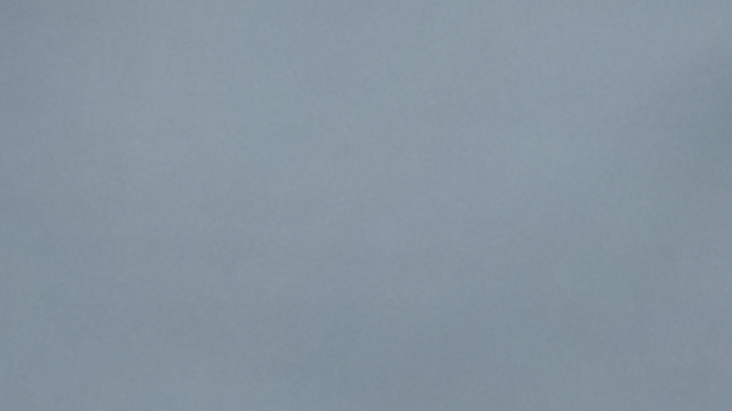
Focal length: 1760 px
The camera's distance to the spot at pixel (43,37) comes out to 4.9 inches.
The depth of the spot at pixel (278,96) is 5.1 inches.
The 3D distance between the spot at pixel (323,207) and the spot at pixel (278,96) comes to 0.4 inches.
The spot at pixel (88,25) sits 4.9 inches from the camera.
